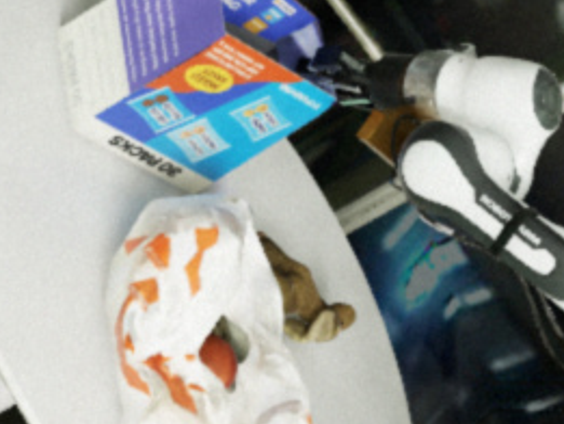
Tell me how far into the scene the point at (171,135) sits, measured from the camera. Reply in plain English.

I'd estimate 1.70 m.

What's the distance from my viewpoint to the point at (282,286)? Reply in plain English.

About 1.79 m from the camera.

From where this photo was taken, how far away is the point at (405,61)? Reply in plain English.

The depth is 1.66 m.

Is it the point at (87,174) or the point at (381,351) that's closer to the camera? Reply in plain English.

the point at (87,174)

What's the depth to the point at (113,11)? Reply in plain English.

Around 1.68 m.

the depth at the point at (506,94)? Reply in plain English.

I'd estimate 1.55 m.

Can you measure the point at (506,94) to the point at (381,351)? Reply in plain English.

Approximately 0.64 m.

